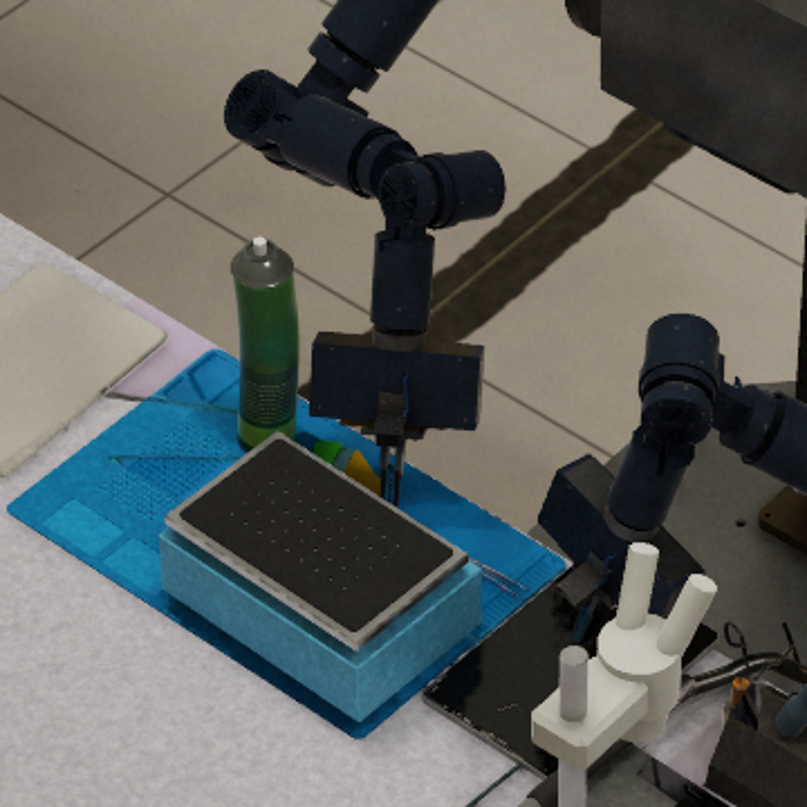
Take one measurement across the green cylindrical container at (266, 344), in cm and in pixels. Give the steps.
Actual size ≈ 5.7 cm
Opposite edges: (240, 345), (300, 343)
Size in pixels = sqrt((300 - 240)^2 + (345 - 343)^2) = 60 px
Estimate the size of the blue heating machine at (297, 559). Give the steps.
Actual size ≈ 27.6 cm
Opposite edges: (196, 491), (440, 656)
Size in pixels = sqrt((440 - 196)^2 + (656 - 491)^2) = 295 px
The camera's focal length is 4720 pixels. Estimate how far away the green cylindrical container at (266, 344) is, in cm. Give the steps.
Distance from the camera = focal length * actual size / size in pixels = 4720 * 5.7 / 60 = 448.4 cm
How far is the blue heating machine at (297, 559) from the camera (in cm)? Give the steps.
Distance from the camera = focal length * actual size / size in pixels = 4720 * 27.6 / 295 = 441.6 cm
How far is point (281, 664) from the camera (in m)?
4.380
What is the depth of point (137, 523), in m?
4.540
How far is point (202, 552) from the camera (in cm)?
439.1
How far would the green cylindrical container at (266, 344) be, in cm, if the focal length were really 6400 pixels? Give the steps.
Distance from the camera = focal length * actual size / size in pixels = 6400 * 5.7 / 60 = 608.0 cm
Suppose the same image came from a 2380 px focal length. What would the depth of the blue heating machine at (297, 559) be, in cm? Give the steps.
Distance from the camera = focal length * actual size / size in pixels = 2380 * 27.6 / 295 = 222.7 cm
